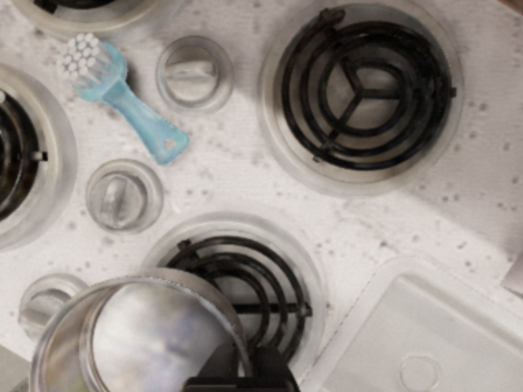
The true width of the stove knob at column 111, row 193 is 0.037 m.
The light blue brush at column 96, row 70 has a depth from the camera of 0.156 m.
